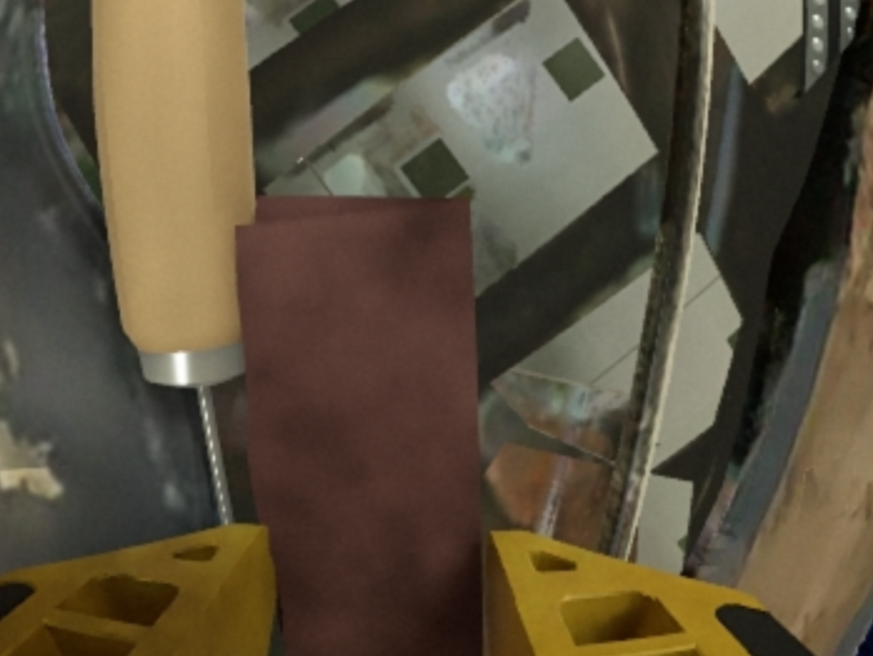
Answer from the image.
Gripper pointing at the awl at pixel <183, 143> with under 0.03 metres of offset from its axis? no
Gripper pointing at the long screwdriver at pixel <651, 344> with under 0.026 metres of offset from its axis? no
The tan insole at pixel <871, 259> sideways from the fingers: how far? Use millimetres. 90 millimetres right
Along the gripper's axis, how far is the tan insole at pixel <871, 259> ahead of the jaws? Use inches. 1.2 inches
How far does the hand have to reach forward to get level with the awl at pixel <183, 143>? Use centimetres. 1.5 centimetres
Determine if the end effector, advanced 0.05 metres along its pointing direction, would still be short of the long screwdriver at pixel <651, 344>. no
